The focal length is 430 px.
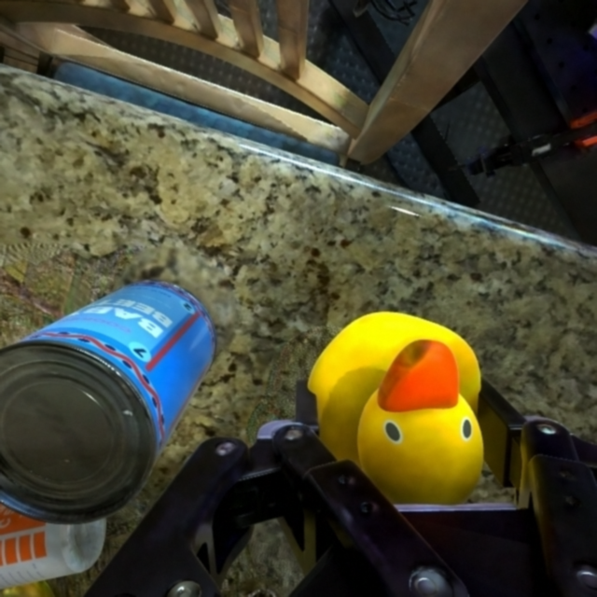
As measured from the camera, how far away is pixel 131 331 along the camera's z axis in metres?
0.183

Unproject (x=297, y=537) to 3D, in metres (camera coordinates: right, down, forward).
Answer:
(0.000, 0.061, 0.110)

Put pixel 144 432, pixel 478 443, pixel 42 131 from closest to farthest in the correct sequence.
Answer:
pixel 478 443, pixel 144 432, pixel 42 131

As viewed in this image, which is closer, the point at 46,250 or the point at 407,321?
the point at 407,321

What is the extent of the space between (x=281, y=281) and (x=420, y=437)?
0.162 m

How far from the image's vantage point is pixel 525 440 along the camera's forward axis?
0.115 m

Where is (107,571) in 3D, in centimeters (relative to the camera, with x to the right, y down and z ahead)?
(-3.4, 4.8, 7.7)

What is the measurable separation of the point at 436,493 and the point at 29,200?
0.850ft

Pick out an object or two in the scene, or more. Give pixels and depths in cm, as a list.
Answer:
- blue can [81, 441]: 16.4 cm

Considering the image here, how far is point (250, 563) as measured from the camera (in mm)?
305

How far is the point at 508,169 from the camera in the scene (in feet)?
3.744

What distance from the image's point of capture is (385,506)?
3.31 inches

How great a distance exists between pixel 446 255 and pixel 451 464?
166 millimetres

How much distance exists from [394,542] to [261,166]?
209mm

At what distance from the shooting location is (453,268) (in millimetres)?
254

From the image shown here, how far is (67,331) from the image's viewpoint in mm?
165

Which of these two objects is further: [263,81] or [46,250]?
[263,81]

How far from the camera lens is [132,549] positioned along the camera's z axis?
8.1 cm
